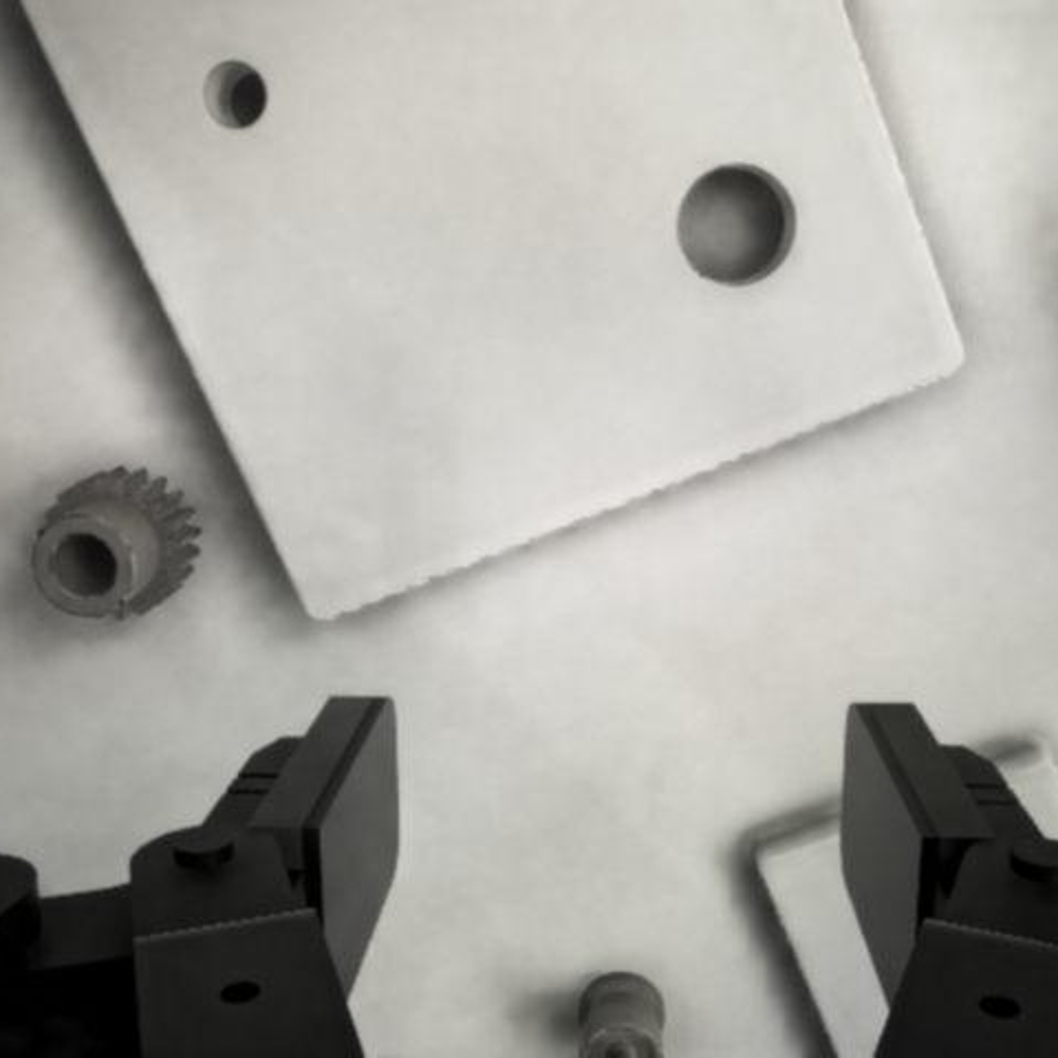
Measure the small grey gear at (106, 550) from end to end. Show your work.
Real size: about 2.5 cm
Endpoints: (41, 591), (176, 507)
Apparent size = sqrt((176 - 41)^2 + (591 - 507)^2) = 159 px
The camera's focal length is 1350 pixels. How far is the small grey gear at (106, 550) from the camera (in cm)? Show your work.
Depth = focal length * real size / apparent size = 1350 * 2.5 / 159 = 21.2 cm
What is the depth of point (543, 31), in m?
0.19
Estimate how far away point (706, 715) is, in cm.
22.2
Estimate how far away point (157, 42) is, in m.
0.19
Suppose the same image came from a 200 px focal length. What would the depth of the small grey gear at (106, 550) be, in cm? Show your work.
Depth = focal length * real size / apparent size = 200 * 2.5 / 159 = 3.1 cm
